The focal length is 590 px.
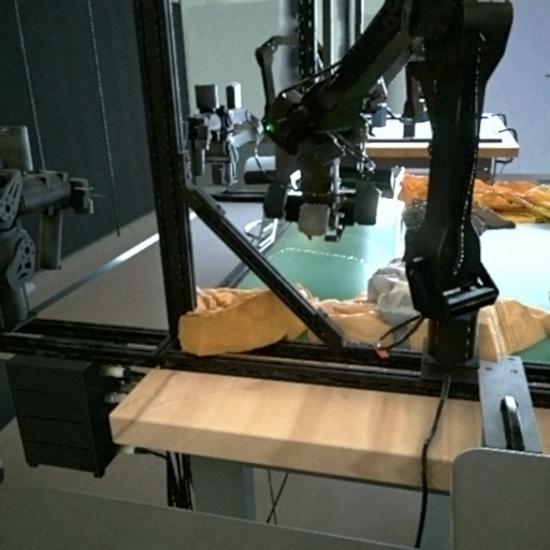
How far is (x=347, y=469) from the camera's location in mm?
620

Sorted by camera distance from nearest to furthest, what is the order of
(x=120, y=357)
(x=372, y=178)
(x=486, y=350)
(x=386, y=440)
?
(x=386, y=440), (x=486, y=350), (x=120, y=357), (x=372, y=178)

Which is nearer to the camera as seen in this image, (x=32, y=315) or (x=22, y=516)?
(x=22, y=516)

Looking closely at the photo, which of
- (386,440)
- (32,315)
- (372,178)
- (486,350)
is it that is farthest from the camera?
(372,178)

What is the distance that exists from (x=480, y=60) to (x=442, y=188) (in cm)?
13.2

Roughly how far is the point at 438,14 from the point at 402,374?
392mm

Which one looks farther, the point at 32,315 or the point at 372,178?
the point at 372,178

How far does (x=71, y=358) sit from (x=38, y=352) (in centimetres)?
5.2

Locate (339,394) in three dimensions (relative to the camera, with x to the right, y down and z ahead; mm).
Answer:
(77, 142, 705)

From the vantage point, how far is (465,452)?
1.150ft

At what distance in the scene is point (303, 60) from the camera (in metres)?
1.487

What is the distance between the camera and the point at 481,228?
127.1 centimetres

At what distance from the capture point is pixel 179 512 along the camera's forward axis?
0.423 metres

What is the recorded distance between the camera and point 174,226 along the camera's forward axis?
767 millimetres

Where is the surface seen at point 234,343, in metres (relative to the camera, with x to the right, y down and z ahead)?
(-0.052, 0.088, 0.766)

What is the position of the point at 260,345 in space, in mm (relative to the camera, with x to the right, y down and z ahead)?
(-19, 92, 772)

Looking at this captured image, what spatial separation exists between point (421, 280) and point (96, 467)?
522mm

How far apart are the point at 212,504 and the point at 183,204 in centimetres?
38.7

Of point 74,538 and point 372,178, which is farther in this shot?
point 372,178

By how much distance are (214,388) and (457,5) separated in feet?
1.620

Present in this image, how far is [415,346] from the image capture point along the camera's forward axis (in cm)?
76.3

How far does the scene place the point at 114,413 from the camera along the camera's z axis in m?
0.686

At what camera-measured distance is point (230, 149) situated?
1.618 meters
